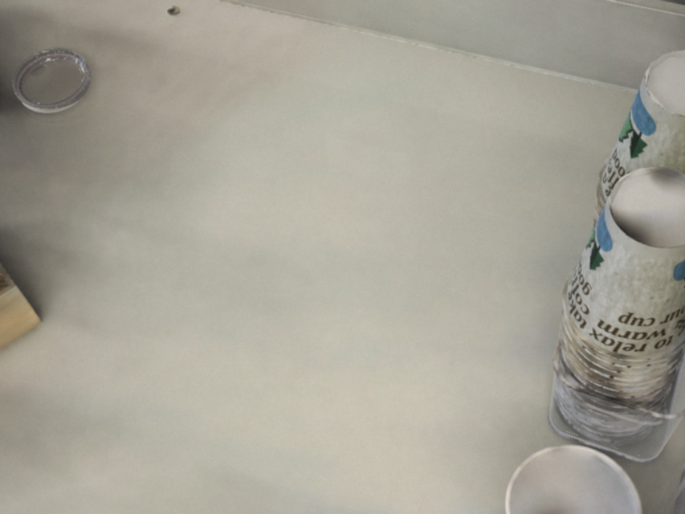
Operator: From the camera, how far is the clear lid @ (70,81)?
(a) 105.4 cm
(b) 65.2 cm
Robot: (a) 105.4 cm
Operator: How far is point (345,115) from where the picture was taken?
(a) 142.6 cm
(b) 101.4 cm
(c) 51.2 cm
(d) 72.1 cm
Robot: (b) 101.4 cm
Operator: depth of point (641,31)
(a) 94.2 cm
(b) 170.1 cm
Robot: (a) 94.2 cm
